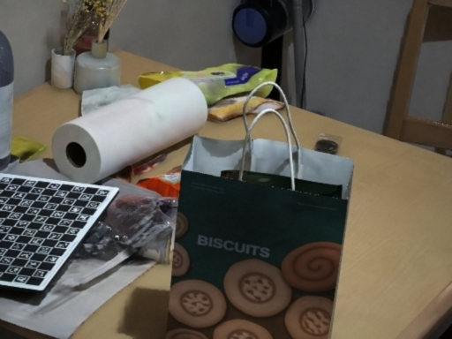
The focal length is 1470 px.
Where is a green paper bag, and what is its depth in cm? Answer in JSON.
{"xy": [220, 259], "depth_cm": 186.6}
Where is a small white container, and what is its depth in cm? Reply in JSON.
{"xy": [64, 69], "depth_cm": 264.9}
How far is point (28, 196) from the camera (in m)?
2.222
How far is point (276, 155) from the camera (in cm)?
192.2
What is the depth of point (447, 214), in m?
2.376
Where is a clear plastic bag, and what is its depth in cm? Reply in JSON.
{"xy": [128, 210], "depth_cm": 217.2}
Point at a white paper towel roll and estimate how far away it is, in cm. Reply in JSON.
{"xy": [102, 142], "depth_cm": 229.1}
